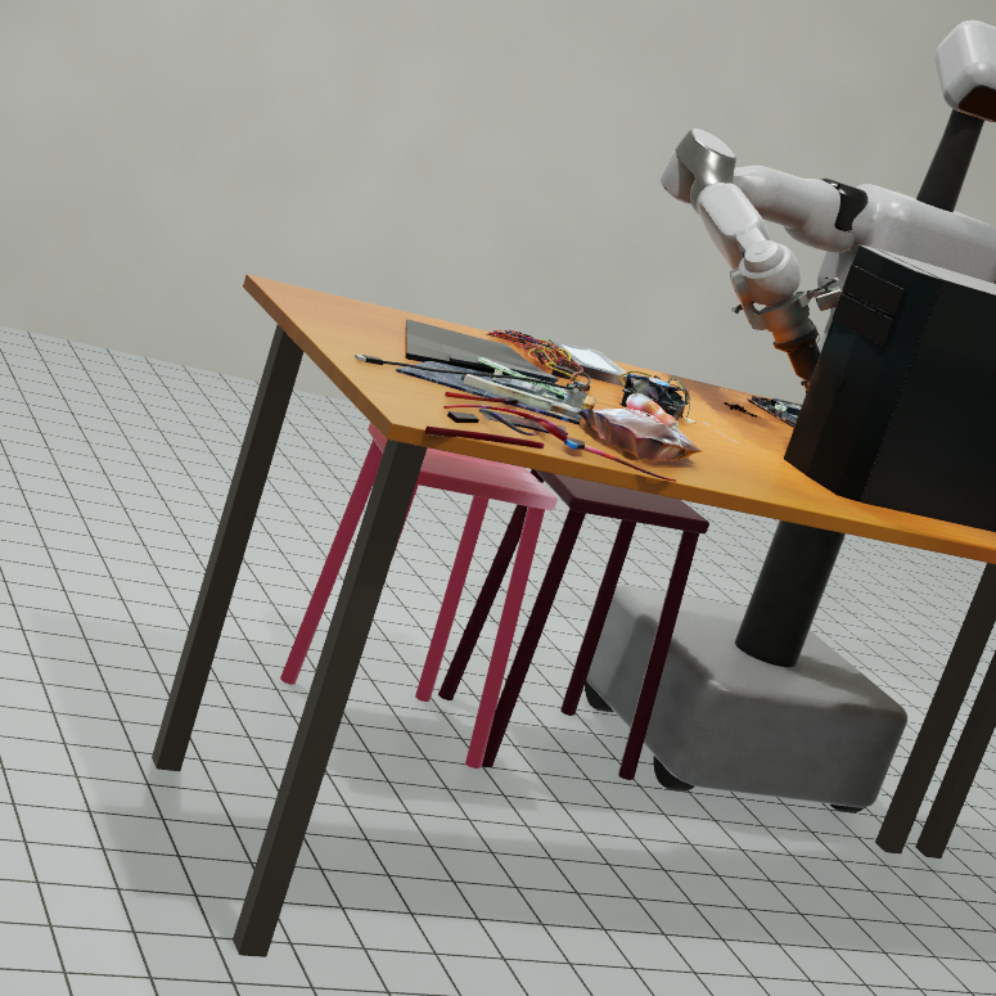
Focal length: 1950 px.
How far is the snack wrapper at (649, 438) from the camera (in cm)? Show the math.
Actual size ≈ 14.8 cm
Edge pixels: (590, 409), (686, 457)
Size in the image = √((686 - 590)² + (457 - 409)²) = 107 px
Distance from the camera = focal length · actual size / size in the image = 1950 · 14.8 / 107 = 269.7 cm
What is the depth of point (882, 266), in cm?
279.8
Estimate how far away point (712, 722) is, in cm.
360.4
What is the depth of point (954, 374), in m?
2.812
